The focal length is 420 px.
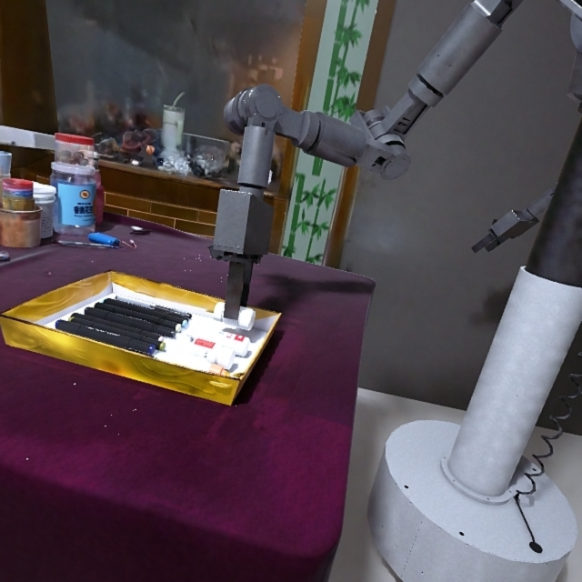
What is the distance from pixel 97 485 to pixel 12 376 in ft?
0.69

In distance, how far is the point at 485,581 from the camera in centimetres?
98.1

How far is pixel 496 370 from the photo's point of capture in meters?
1.04

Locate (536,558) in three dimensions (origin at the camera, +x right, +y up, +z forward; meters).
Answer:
(0.560, -0.612, 0.967)

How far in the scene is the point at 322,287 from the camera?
3.370ft

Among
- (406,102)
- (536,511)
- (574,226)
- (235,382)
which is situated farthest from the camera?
(536,511)

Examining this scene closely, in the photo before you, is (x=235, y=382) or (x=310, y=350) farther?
(x=310, y=350)

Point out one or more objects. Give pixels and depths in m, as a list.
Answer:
- clear jar [62,152]: 0.985 m
- striped cylinder [15,193]: 0.862 m
- black marker [107,328]: 0.610 m

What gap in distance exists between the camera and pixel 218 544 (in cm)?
36.0

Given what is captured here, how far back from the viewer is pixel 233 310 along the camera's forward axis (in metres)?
0.65

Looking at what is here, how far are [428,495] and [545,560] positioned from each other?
0.27 m

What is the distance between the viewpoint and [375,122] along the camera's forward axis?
848 mm

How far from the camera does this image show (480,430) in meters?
1.09

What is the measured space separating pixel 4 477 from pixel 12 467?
0.048 feet

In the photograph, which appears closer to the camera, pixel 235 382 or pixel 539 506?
pixel 235 382

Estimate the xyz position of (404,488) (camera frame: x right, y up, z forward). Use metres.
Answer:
(0.294, -0.514, 1.100)

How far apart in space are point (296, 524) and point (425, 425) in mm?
1129

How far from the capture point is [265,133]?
63.5 centimetres
